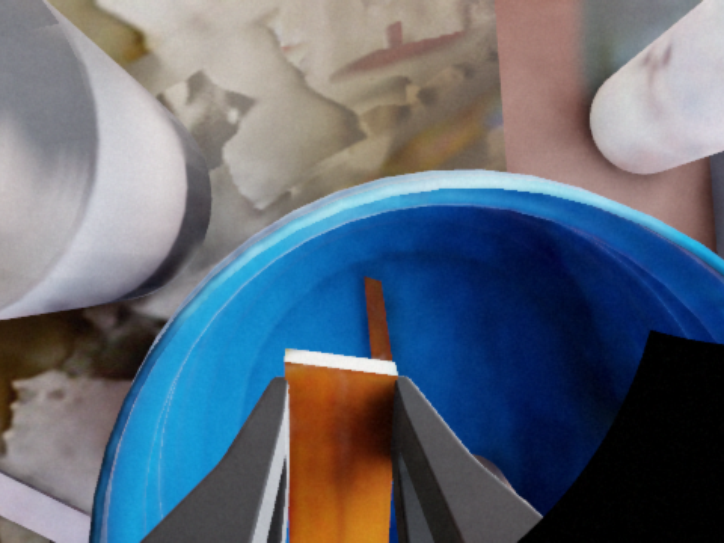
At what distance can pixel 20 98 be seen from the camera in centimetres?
12.7

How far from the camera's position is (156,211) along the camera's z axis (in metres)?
0.202

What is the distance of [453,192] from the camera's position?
6.75 inches

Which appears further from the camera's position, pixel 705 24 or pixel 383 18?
pixel 383 18

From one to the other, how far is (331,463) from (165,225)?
12.0cm

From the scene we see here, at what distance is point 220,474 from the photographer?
87 mm

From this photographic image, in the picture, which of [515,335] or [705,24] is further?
[515,335]

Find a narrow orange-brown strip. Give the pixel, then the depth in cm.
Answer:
(376,311), 27.4 cm

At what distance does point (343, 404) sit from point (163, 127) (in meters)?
0.135

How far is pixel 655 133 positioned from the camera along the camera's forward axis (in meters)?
0.274

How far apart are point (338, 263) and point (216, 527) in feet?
0.668

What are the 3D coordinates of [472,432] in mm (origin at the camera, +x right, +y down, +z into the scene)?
(48, 70, 279)

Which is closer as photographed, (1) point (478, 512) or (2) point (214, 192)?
(1) point (478, 512)

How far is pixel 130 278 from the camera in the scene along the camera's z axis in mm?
214

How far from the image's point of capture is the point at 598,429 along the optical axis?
279 millimetres

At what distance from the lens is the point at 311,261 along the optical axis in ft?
0.882

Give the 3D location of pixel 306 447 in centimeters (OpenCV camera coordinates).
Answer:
(-1.1, 3.6, 12.8)

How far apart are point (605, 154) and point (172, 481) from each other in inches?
10.07
